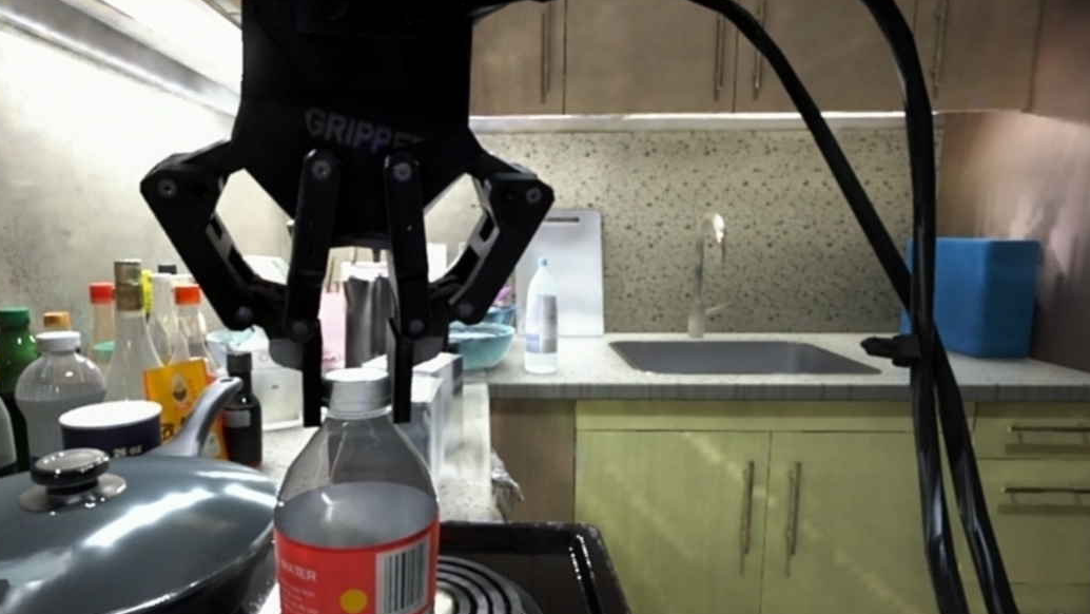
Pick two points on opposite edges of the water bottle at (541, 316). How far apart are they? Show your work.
Real size ≈ 24.9 cm
Edge pixels: (541, 258), (541, 373)
Apparent size = 373 - 258 = 115 px
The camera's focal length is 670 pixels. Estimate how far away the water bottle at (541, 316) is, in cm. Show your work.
Depth = focal length · real size / apparent size = 670 · 24.9 / 115 = 145.1 cm
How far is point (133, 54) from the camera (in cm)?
112.6
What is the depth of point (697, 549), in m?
1.448
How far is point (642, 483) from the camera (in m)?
1.432
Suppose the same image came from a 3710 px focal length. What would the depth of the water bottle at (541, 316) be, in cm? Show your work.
Depth = focal length · real size / apparent size = 3710 · 24.9 / 115 = 803.3 cm
